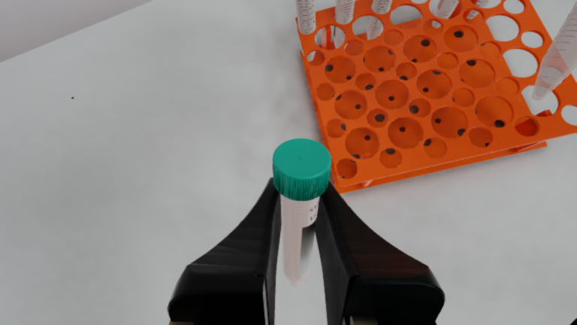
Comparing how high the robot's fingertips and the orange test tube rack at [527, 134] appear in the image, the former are lower.
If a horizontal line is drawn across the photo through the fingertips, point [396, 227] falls below it.
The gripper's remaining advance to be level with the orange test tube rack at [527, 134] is 10.7 cm.
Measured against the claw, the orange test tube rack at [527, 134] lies right.
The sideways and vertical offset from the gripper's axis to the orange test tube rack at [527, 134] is 20.6 cm to the right and 2.0 cm down.
